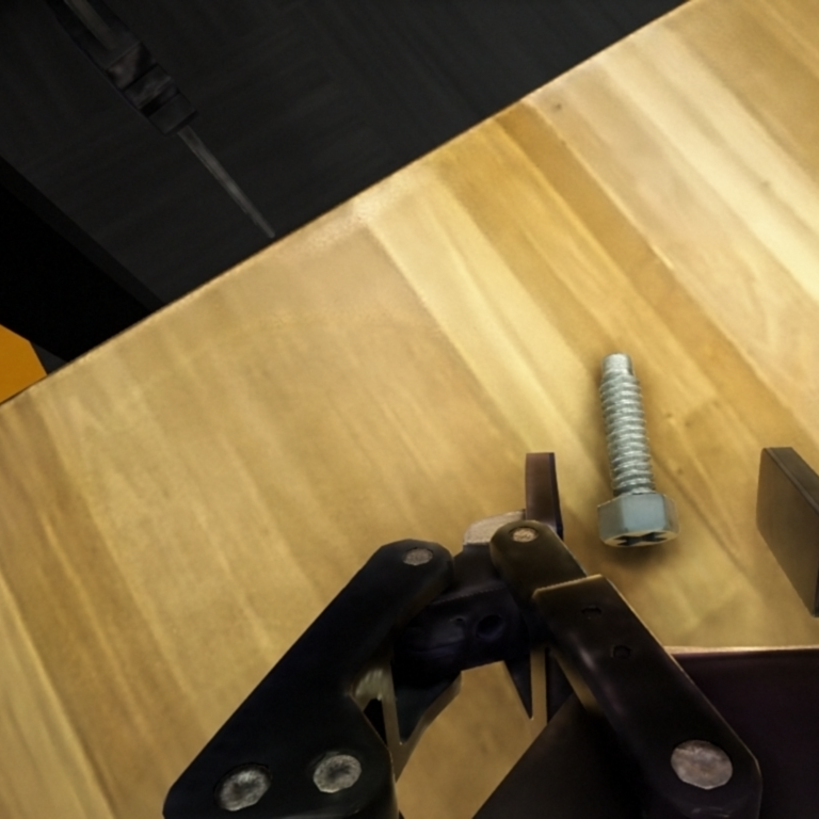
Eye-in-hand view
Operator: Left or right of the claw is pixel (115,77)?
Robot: left
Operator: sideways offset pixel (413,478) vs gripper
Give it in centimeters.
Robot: 6.2 centimeters left
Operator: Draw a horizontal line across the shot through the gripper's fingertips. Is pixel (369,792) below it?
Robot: yes
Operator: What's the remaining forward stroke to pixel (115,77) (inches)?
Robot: 6.5 inches
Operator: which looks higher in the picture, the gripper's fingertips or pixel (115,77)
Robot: pixel (115,77)
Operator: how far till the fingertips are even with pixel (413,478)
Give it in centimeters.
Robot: 1.7 centimeters
